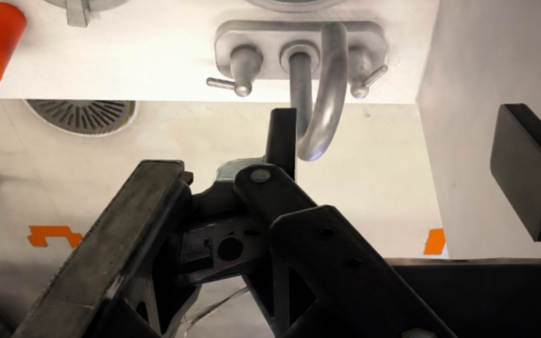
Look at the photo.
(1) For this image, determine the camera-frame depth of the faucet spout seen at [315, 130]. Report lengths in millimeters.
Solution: About 405 mm
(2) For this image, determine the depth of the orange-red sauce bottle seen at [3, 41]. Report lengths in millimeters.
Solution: About 489 mm
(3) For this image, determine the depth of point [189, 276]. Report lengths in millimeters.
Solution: About 124 mm
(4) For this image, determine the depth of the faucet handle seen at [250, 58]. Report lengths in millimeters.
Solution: About 521 mm
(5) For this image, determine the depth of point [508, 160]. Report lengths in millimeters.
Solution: About 156 mm
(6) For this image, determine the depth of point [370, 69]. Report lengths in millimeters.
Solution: About 523 mm
